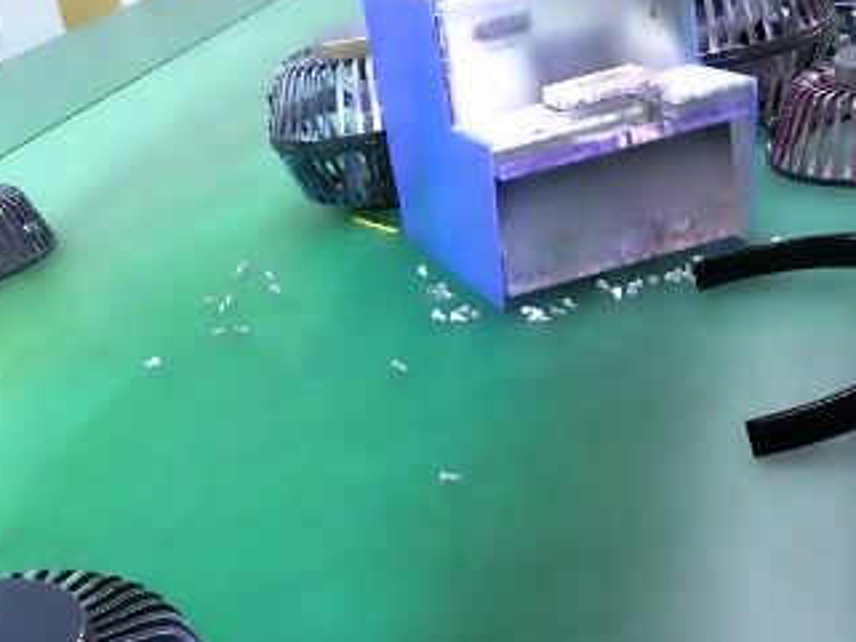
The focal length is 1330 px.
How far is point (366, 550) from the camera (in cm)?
42.9
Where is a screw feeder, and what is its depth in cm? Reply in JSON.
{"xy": [500, 163], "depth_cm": 56.0}
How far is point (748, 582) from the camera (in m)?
0.368
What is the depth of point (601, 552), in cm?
39.7
